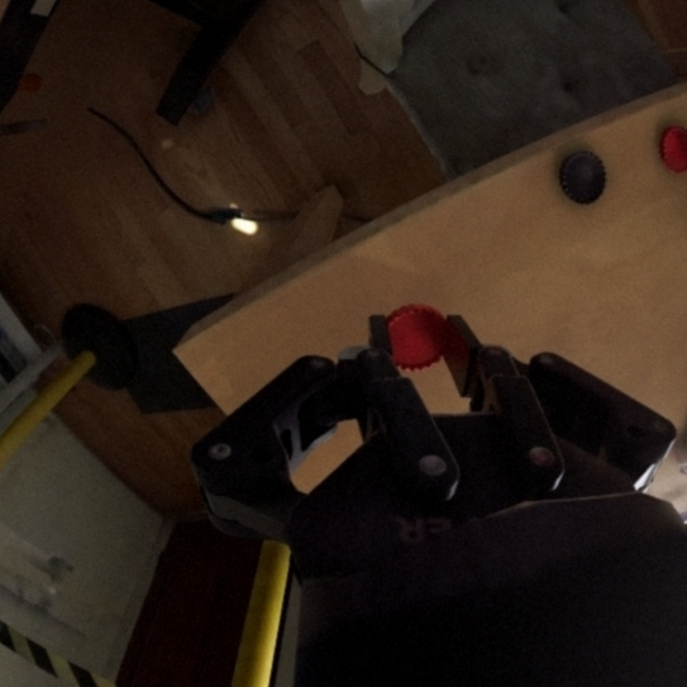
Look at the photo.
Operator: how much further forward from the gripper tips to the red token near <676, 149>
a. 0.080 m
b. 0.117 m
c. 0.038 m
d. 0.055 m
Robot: c
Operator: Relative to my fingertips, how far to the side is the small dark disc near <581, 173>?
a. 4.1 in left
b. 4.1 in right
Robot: b
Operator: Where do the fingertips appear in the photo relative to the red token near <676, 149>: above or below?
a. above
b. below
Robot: b
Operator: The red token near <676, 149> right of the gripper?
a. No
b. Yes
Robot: b
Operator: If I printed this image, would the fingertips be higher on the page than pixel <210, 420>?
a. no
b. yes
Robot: b
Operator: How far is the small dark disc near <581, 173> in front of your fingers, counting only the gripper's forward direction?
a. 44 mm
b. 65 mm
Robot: a
